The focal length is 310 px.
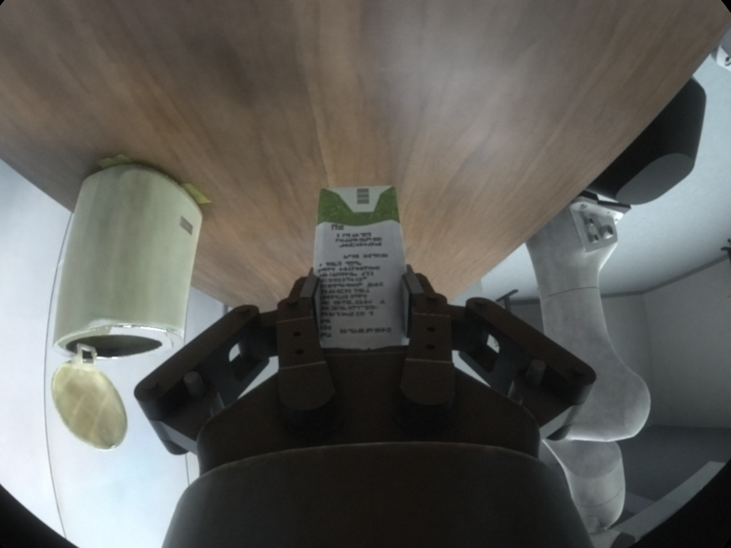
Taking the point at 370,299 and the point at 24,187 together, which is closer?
the point at 370,299

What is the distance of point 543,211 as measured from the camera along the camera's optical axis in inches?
12.56

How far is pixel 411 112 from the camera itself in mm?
188

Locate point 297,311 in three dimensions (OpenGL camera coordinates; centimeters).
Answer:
(-2.5, -1.4, -11.1)

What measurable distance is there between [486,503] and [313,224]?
0.340 metres

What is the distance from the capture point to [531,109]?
0.175m

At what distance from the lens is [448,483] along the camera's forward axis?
26 mm

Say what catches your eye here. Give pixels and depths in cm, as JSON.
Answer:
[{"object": "cream colored bin", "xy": [116, 223], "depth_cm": 18.9}]

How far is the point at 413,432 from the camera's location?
61mm

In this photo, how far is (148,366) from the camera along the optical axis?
19.99 inches

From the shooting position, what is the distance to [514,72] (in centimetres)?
14.7

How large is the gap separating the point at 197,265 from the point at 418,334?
0.472 meters

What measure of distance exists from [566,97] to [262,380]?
0.915 m

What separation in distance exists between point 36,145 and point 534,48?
14.99 inches

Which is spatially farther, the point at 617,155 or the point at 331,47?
the point at 617,155

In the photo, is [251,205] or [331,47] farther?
[251,205]

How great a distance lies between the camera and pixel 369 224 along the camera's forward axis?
0.148 metres

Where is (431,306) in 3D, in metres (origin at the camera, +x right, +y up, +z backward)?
(0.024, -0.012, -0.113)
